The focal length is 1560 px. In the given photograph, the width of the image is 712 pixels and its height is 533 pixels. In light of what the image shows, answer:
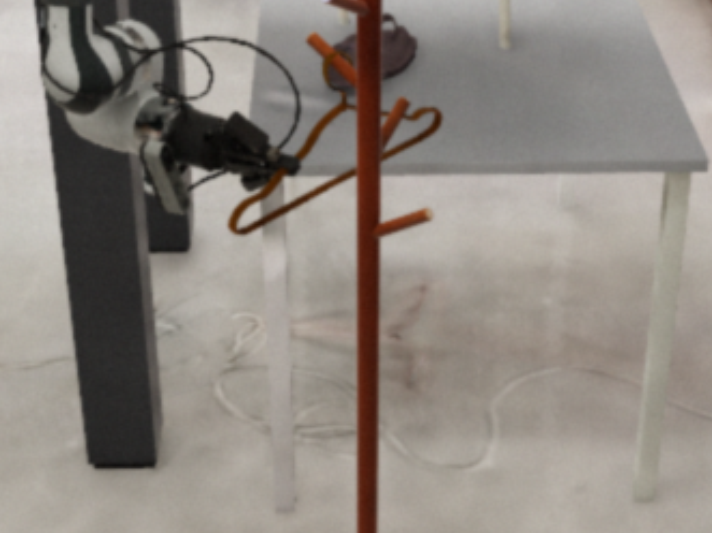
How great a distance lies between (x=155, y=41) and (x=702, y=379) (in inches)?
63.13

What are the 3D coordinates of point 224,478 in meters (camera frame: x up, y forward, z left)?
(-0.404, 2.996, 0.250)

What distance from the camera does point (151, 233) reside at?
3.665 m

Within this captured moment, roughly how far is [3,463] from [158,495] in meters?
0.322

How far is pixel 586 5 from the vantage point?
307.3 cm

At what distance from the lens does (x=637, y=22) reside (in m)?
3.000

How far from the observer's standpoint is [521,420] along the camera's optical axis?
3.141 m

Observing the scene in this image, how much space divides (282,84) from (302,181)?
42.68 inches

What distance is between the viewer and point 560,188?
3859mm

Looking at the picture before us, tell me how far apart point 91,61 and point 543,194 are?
2084 millimetres

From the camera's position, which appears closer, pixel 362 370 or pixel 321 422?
pixel 362 370

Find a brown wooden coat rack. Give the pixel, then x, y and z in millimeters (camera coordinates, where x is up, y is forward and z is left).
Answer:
[368, 22], at (310, 1973, -16)

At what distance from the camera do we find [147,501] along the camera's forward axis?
9.644 ft

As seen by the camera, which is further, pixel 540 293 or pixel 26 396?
pixel 540 293

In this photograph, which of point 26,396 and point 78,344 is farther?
point 26,396

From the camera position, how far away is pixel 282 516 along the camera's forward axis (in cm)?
289.9

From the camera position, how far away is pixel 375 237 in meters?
2.139

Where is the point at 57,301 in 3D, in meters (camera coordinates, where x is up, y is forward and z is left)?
(-0.079, 3.524, 0.667)
